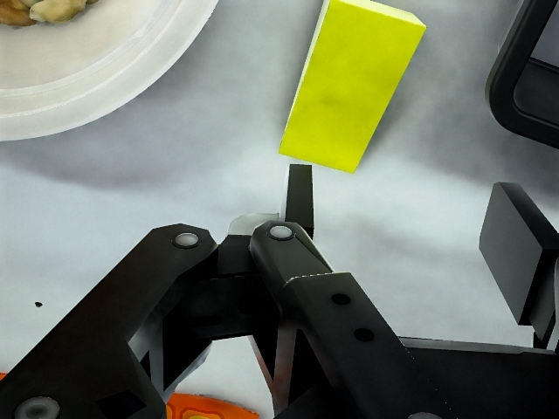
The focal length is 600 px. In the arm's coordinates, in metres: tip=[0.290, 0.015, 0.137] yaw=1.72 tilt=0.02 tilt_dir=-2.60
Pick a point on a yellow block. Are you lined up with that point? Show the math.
Yellow block: at (347, 98)
Where the gripper would land: (373, 136)
Offset right in the image ≈ -0.013 m
Offset up in the image ≈ 0.017 m
Image right, in the arm's axes = (cos(yaw), sin(yaw)) = (cos(1.72), sin(1.72)) = (-0.149, 0.989)
Image up, in the arm's axes = (-sin(yaw), cos(yaw)) = (-0.989, -0.149)
Move = offset right × image right + offset up × image up = -0.013 × (-0.149, 0.989) + 0.017 × (-0.989, -0.149) = (-0.015, -0.015) m
Goal = tip + move = (0.290, 0.015) + (-0.015, -0.015) = (0.275, 0.000) m
Length of the move = √((-0.015)² + (-0.015)²) = 0.021 m
Lined up (within 0.02 m)? 0.021 ≥ 0.02, so no
